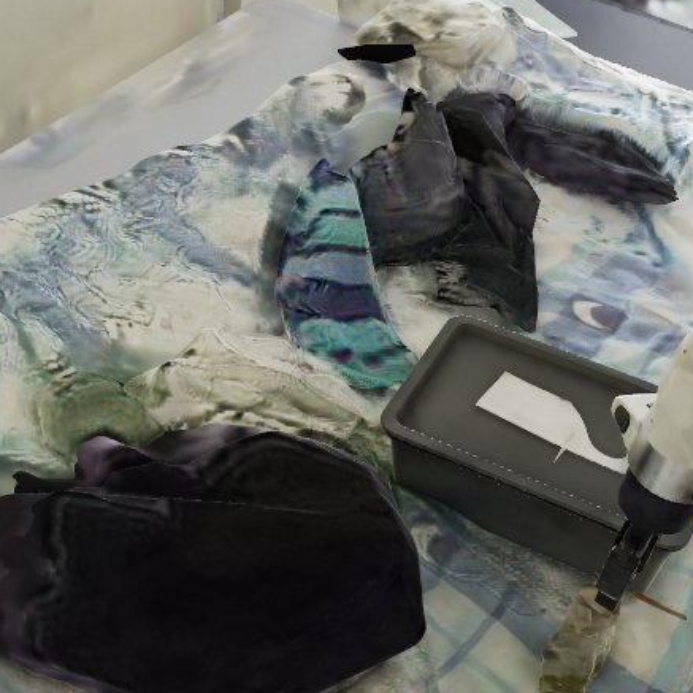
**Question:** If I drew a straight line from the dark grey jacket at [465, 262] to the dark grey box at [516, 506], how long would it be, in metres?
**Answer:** 0.50 metres.

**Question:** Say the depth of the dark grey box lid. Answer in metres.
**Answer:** 1.49 metres.

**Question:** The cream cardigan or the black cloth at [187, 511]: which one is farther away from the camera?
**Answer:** The cream cardigan.

